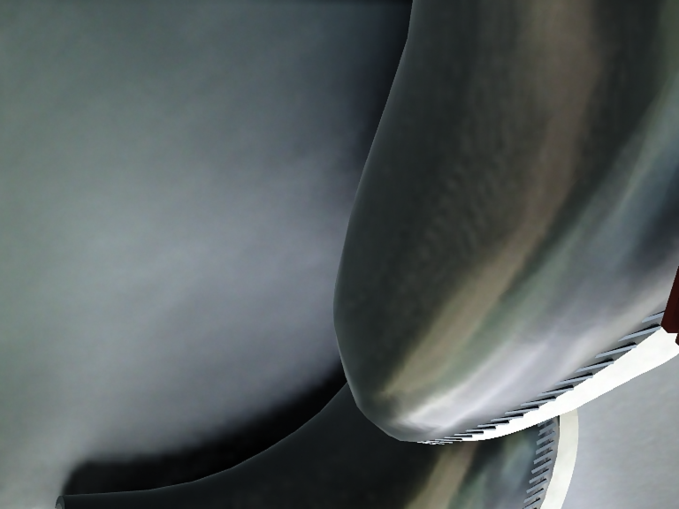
Work out how far the surface at (335,185) is from the camera's viewpoint.
17.4 centimeters

Depth estimate for the surface at (320,252), please.
19.1 centimeters

Give me the range from the camera to the surface at (312,264).
19.4 centimeters

What distance is the surface at (372,186) from the camera at?
13.2 centimeters

how far is the surface at (199,248) from the surface at (372,186) in real life
7.3 centimeters

